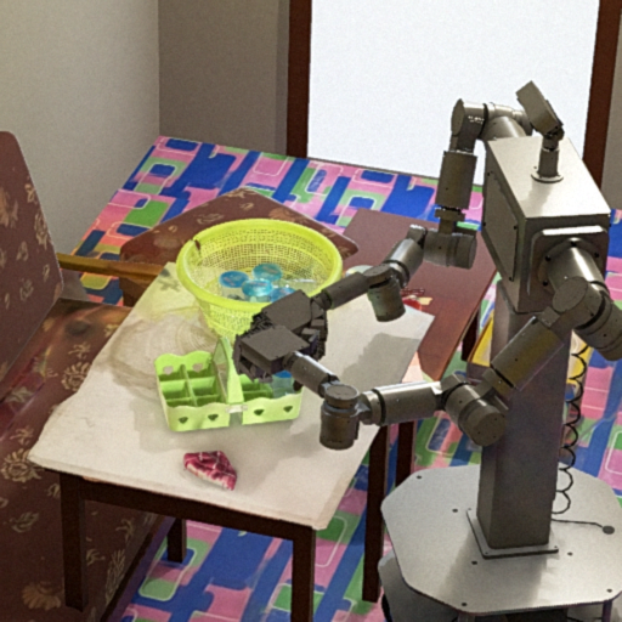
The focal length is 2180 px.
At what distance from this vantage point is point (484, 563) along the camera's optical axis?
15.797ft

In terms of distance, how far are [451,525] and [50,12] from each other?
6.727 feet

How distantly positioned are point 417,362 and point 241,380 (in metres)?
0.954

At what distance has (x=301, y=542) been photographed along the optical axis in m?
4.384

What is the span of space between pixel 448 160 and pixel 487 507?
2.528 feet

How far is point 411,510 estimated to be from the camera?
4964 mm

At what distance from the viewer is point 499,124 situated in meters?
4.692

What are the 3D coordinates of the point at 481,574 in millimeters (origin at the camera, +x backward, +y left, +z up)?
(-4783, -375, -578)

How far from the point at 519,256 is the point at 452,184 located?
0.450 metres

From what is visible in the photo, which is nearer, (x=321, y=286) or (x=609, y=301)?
(x=609, y=301)

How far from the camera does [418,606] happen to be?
4.955m

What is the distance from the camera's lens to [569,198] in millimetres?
4332

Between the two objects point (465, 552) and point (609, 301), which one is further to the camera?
point (465, 552)

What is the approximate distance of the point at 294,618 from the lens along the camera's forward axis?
14.758 ft

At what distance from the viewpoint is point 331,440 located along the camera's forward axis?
403.9cm

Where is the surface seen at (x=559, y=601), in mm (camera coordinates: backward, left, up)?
(-4712, -538, -630)

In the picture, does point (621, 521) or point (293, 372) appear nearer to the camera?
point (293, 372)
